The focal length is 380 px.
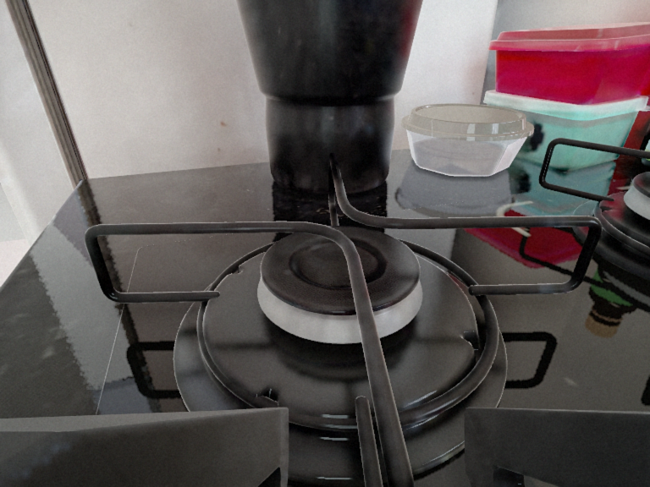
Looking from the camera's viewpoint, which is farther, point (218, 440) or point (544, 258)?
point (544, 258)

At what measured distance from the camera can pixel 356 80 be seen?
274 millimetres

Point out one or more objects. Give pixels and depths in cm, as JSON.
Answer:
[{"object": "black metal grate", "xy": [393, 441], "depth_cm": 7.1}]

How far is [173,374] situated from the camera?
15.1 centimetres

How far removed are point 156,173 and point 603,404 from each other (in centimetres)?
39.1

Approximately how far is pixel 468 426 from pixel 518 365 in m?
0.09

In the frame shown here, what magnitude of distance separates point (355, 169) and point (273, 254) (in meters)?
0.17

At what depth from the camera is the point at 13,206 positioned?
441 mm

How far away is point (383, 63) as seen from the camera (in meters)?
0.28

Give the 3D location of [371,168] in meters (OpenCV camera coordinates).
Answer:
(0.039, -0.064, 0.322)

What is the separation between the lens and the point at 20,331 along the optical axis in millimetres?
180

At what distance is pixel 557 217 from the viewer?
6.15 inches

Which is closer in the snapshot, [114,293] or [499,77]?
[114,293]

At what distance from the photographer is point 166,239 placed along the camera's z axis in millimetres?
260

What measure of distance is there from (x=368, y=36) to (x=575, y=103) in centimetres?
23.4

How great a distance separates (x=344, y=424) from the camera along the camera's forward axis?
4.60 inches

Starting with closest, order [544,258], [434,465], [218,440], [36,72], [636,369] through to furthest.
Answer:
[218,440], [434,465], [636,369], [544,258], [36,72]

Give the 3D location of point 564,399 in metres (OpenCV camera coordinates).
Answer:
(0.089, 0.058, 0.140)
